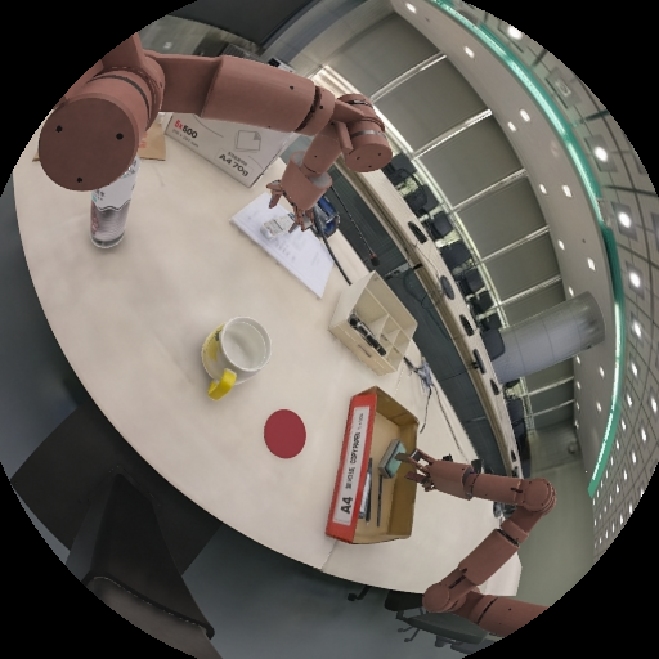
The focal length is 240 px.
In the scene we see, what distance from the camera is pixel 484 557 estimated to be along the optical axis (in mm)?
210

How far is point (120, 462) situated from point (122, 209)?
2.156ft

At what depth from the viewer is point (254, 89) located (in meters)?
0.123

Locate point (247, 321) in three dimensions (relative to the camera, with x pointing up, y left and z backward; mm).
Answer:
(12, 118, -340)

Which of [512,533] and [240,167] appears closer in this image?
[512,533]

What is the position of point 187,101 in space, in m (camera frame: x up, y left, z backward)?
(0.198, 0.123, -0.118)

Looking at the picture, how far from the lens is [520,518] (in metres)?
0.232

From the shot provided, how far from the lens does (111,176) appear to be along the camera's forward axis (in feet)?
0.262

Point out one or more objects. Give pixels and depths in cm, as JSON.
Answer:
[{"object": "green whiteboard eraser", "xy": [390, 469], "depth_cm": 51.1}, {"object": "white mug", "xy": [245, 359], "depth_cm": 39.7}, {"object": "red round coaster", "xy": [283, 438], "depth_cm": 39.5}, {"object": "white remote control", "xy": [272, 227], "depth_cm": 54.2}, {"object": "small white open box", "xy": [371, 297], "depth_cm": 61.4}, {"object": "cardboard tray", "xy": [379, 415], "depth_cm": 60.7}]

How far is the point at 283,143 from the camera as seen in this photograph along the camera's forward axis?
459 mm

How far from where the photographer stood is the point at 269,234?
20.89 inches

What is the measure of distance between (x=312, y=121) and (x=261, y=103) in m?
0.056

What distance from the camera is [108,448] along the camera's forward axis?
0.427 metres

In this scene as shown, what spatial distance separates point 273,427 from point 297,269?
1.231 ft

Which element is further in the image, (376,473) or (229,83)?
(376,473)

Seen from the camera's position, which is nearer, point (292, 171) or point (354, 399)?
point (292, 171)

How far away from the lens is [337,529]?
0.352m

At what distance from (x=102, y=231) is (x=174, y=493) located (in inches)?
27.89
